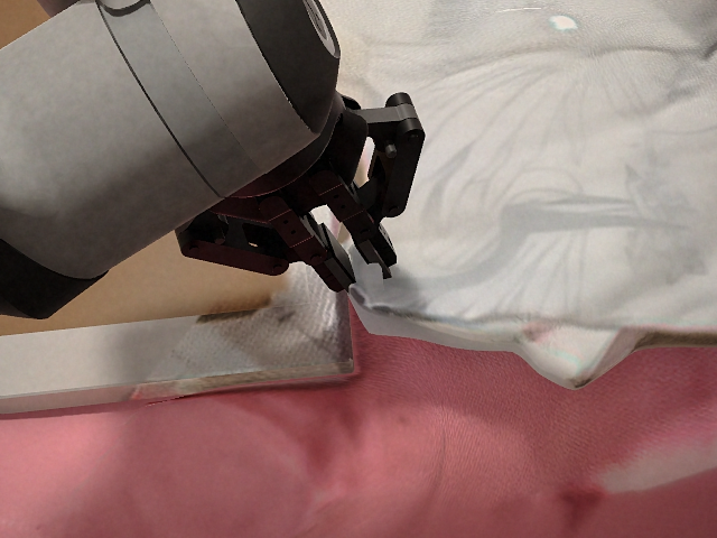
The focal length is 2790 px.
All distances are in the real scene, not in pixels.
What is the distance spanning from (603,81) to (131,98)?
43.3cm

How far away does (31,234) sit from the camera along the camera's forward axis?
1058mm

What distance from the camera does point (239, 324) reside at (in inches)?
54.74

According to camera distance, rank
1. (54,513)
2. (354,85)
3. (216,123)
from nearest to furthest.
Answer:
(216,123), (54,513), (354,85)

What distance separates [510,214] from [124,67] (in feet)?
1.215

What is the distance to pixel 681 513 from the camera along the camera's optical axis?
55.91 inches

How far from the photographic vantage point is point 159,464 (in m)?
1.359

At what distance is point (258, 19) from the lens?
105.0 centimetres

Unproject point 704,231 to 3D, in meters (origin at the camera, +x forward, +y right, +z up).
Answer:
(1.384, 0.172, 0.019)

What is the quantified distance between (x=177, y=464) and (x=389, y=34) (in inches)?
10.28

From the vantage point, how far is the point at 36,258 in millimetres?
1064

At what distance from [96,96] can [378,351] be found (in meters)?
0.367

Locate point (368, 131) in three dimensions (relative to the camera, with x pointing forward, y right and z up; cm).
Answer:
(127.1, 0.4, 6.3)

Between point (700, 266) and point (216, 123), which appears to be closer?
point (216, 123)

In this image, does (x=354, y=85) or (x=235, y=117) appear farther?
(x=354, y=85)

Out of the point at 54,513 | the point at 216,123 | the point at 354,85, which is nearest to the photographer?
the point at 216,123

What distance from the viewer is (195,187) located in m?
1.069

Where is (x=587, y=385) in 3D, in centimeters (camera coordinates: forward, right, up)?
(138.8, 11.4, -5.8)

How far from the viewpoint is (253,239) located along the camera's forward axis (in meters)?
1.330

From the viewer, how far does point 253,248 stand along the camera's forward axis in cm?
130.9

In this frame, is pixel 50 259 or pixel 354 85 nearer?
pixel 50 259

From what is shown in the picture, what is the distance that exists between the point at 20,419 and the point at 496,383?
0.237 meters

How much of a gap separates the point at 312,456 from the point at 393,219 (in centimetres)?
12.4
